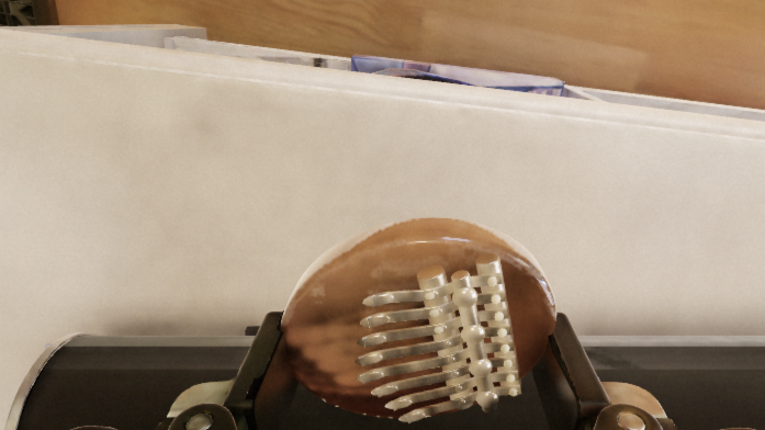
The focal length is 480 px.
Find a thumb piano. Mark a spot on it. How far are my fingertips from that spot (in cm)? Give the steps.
Where the fingertips would meet: at (416, 327), depth ≈ 14.1 cm
Thumb piano: at (446, 285), depth ≈ 10.5 cm
Ahead = object depth − fingertip depth = 10.5 − 14.1 = -3.6 cm
Right of the fingertips ≈ 0.7 cm
Down from the fingertips ≈ -1.2 cm
Distance = √(ahead² + right² + down²) = √((-3.6)² + 0.7² + (-1.2)²) = 3.9 cm
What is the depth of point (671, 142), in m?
0.214
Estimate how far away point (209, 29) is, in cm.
74.7
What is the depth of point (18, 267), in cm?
24.2
